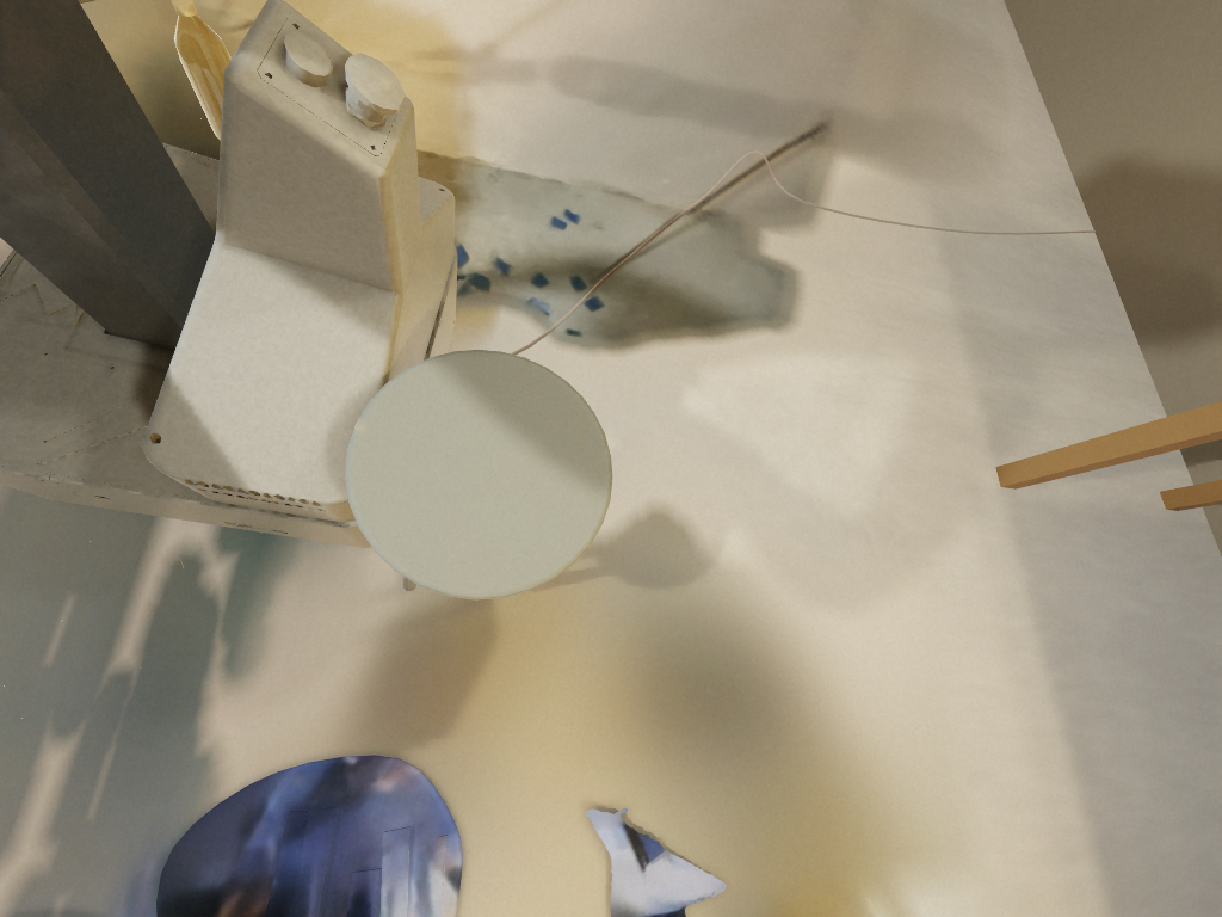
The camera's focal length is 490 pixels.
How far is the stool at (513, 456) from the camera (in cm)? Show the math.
True size ≈ 26.5 cm
Edges: (362, 532), (596, 415)
Size in pixels = √((596 - 362)² + (532 - 415)²) = 262 px
Distance = focal length · true size / size in pixels = 490 · 26.5 / 262 = 49.6 cm
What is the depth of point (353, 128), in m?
0.360
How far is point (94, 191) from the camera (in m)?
0.417
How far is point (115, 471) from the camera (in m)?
0.572
